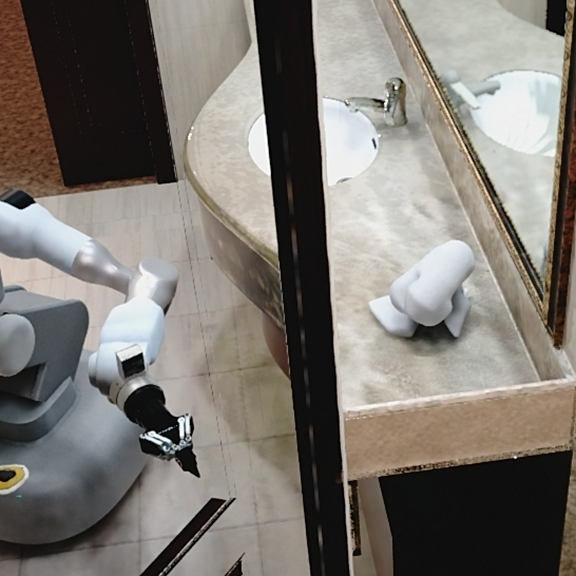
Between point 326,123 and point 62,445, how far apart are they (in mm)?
1100

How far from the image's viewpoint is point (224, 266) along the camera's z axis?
106.03 inches

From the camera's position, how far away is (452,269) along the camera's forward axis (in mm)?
2007

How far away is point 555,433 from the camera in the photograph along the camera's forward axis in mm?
1840

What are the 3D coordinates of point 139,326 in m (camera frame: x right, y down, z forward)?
(-0.264, 0.068, 1.932)

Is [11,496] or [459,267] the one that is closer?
[459,267]

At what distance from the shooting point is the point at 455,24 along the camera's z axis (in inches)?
90.10

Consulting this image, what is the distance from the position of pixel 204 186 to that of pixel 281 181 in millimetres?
1267

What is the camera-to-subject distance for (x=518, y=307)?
206.7cm

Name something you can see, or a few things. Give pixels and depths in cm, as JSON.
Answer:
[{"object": "crumpled towel", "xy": [428, 300], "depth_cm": 198.9}]

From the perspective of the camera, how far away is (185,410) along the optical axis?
314.2 cm

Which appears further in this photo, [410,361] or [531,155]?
[410,361]

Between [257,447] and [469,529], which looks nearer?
[469,529]

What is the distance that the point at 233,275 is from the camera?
265.5 centimetres

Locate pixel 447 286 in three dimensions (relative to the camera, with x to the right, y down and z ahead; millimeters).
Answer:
(295, -3, 2000)

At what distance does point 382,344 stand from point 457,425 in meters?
0.34

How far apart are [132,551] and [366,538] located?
1.946 ft

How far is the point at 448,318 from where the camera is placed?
209.3 centimetres
